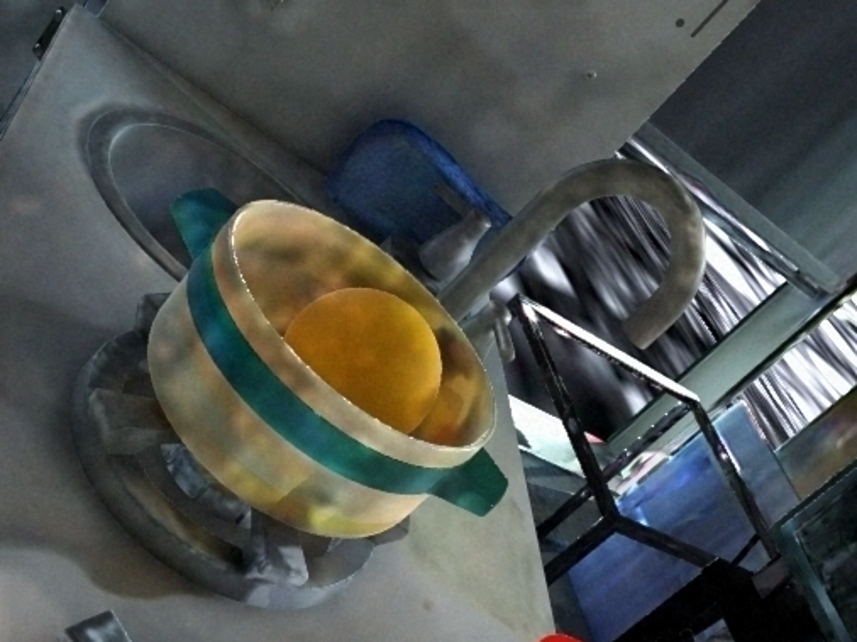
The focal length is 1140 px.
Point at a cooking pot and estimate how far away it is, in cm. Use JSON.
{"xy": [266, 249], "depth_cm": 44.5}
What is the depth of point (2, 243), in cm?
43.9
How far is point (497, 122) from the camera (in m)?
0.701
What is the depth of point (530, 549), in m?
0.571
